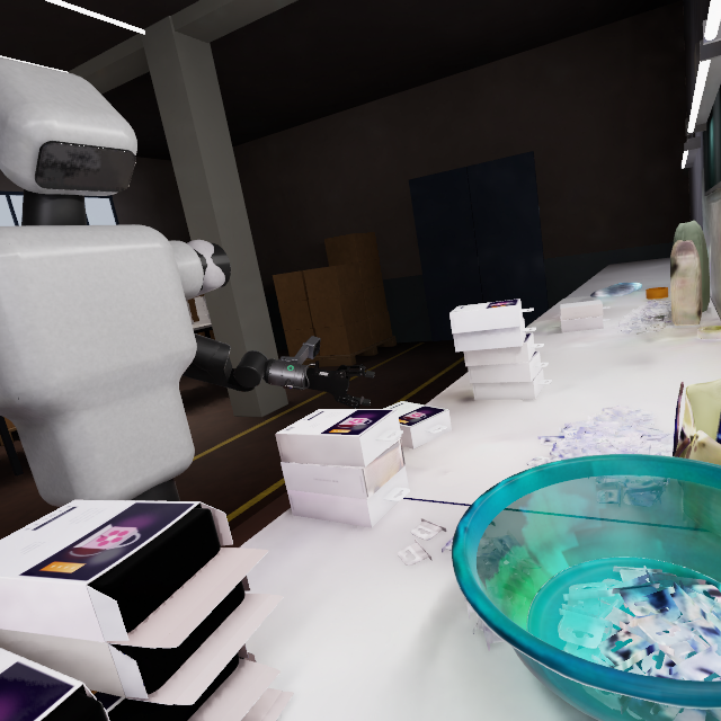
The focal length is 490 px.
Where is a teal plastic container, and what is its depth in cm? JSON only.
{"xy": [525, 532], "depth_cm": 57.5}
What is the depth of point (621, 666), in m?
0.429
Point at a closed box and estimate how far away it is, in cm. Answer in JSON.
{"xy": [359, 445], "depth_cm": 72.2}
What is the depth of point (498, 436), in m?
1.028
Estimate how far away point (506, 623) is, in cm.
36.4
